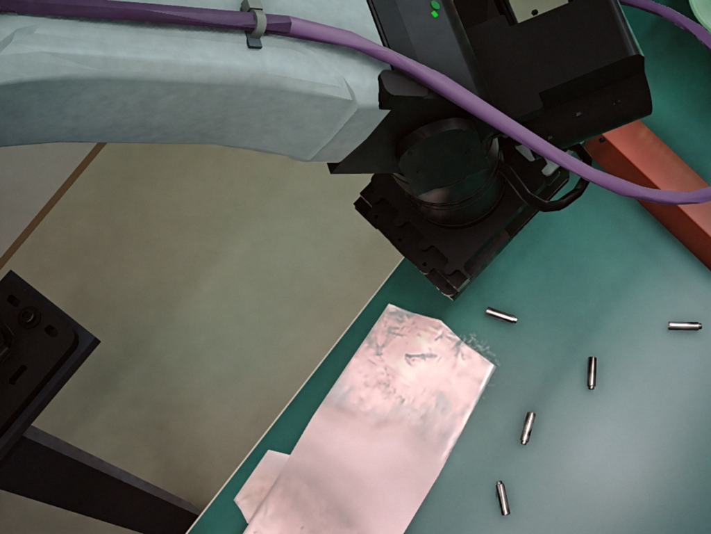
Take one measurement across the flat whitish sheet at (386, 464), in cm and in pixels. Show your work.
Physical span ≈ 9.0 cm
Edges: (318, 407), (425, 496)
Apparent span = sqrt((425 - 318)^2 + (496 - 407)^2) = 139 px
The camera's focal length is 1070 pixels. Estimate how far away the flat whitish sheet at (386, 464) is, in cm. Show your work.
Depth = focal length * physical span / apparent span = 1070 * 9.0 / 139 = 69.3 cm
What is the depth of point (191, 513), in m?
1.268
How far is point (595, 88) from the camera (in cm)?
48.5
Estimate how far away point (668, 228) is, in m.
0.722
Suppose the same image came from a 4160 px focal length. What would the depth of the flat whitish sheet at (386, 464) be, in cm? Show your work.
Depth = focal length * physical span / apparent span = 4160 * 9.0 / 139 = 269.4 cm
